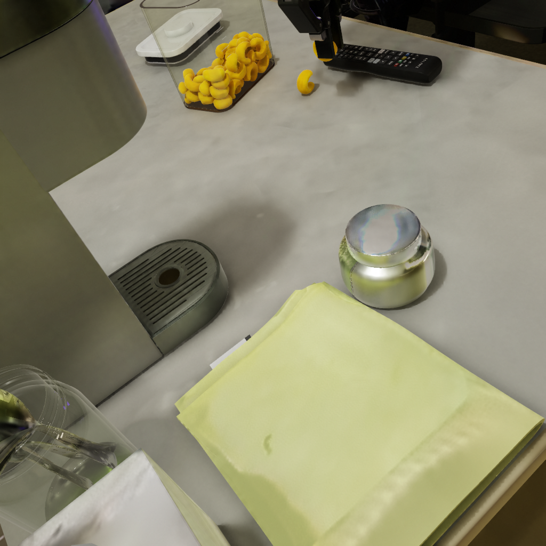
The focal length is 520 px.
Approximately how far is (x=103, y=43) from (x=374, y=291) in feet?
0.888

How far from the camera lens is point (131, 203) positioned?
0.657m

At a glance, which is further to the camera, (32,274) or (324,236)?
(324,236)

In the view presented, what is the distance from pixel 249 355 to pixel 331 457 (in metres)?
0.109

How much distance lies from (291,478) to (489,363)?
0.174 m

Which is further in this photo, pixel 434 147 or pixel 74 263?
pixel 434 147

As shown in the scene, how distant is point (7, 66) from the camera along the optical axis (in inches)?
11.47

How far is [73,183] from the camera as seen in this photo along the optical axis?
724mm

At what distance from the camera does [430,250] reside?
434 millimetres

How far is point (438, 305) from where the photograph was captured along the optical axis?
44.5 centimetres

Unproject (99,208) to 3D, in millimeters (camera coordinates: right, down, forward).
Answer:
(-221, -82, 668)

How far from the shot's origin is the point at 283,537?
0.321 metres

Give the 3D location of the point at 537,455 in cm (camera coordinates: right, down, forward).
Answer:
(17.6, 12.1, 34.8)

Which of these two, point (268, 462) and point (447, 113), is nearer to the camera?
point (268, 462)

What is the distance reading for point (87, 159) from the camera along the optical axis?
34.5 cm

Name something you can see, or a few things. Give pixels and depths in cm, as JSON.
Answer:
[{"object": "black remote control", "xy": [350, 53], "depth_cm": 73.2}, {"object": "puff", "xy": [304, 88], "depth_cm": 71.6}, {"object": "yellow-green cloth", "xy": [307, 424], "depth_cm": 37.1}, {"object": "silver round jar lid", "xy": [372, 229], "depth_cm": 43.8}]

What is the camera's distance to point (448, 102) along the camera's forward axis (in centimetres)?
63.8

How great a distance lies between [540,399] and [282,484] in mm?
191
